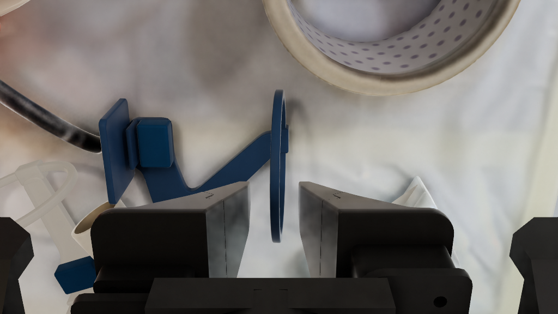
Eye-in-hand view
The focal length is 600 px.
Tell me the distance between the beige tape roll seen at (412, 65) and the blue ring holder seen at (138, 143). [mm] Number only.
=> 126
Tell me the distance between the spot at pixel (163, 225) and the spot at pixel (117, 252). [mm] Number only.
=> 14
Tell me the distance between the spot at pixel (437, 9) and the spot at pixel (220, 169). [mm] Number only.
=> 118
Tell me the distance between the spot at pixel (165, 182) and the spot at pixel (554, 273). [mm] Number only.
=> 191
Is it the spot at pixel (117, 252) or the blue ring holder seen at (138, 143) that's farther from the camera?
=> blue ring holder seen at (138, 143)
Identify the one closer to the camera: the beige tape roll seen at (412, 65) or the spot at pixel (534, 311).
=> spot at pixel (534, 311)
